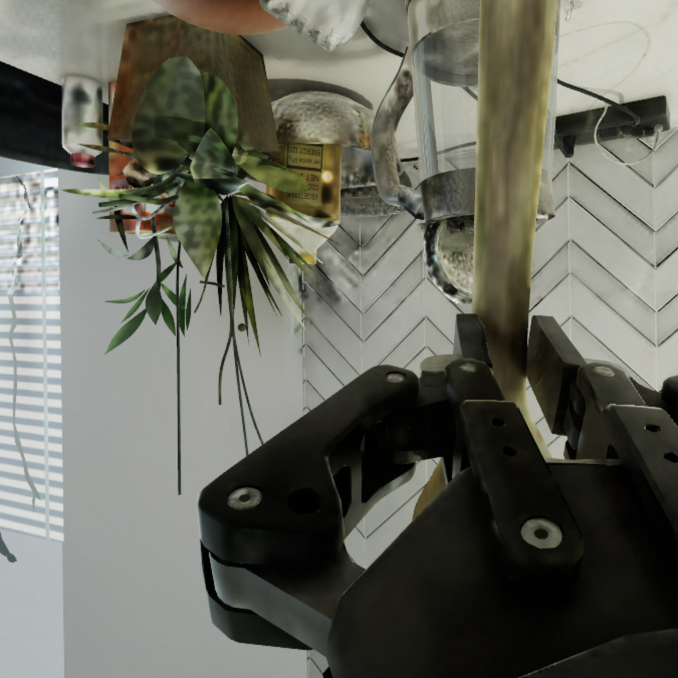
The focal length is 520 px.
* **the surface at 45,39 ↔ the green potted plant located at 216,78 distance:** 27.2 cm
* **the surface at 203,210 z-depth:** 57.9 cm
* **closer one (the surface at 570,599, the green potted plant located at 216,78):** the surface at 570,599
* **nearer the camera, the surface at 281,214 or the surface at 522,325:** the surface at 522,325
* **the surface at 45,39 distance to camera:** 63.9 cm
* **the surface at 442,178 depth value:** 47.0 cm
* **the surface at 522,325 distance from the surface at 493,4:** 9.9 cm
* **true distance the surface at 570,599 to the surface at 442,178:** 44.7 cm
